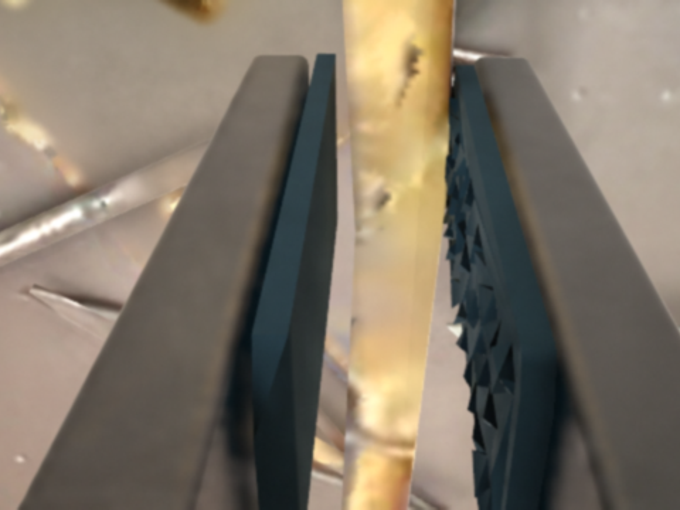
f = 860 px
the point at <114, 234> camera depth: 0.170 m.
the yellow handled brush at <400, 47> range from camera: 0.084 m.
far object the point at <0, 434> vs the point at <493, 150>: The point at <0, 434>.
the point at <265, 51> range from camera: 0.152 m.
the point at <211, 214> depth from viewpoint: 0.060 m.
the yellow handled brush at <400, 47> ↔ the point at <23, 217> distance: 0.109 m.
